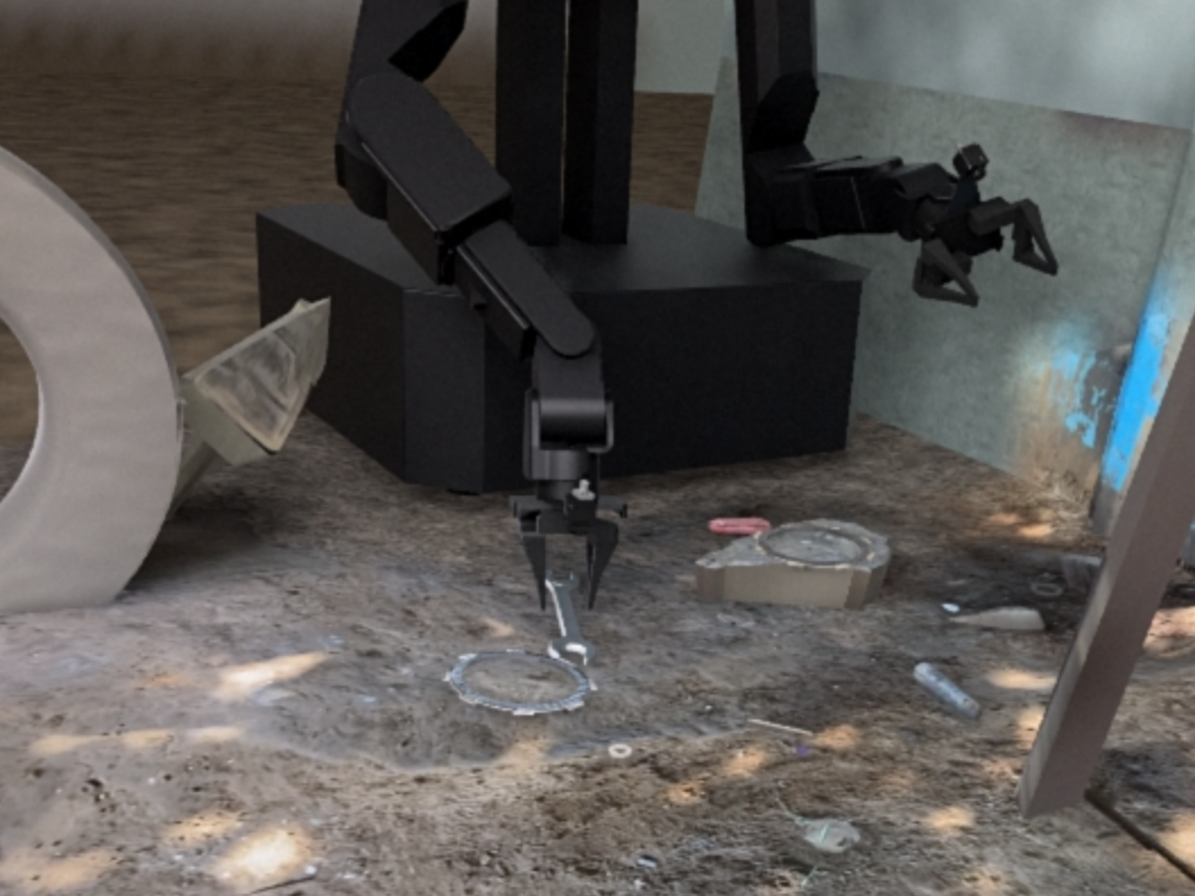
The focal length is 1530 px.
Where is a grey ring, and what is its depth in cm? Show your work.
Location: (582, 684)
Opposite edges: (450, 682), (595, 682)
Size in pixels = 595 − 450 = 145 px
Real size ≈ 11.9 cm
Distance = focal length × real size ÷ size in pixels = 1530 × 11.9 ÷ 145 = 125.6 cm
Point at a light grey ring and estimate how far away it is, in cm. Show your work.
Location: (100, 347)
Opposite edges: (39, 172), (39, 610)
Size in pixels = 610 − 172 = 438 px
Real size ≈ 36.4 cm
Distance = focal length × real size ÷ size in pixels = 1530 × 36.4 ÷ 438 = 127.2 cm
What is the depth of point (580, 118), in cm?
186.2
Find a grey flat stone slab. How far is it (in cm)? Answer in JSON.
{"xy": [759, 575], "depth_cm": 148.5}
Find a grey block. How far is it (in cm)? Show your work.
Location: (241, 428)
Opposite edges: (214, 357), (275, 452)
Size in pixels = √((275 − 214)² + (452 − 357)²) = 113 px
Real size ≈ 10.7 cm
Distance = focal length × real size ÷ size in pixels = 1530 × 10.7 ÷ 113 = 144.9 cm
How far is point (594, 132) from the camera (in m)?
1.840
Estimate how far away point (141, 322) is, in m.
1.224
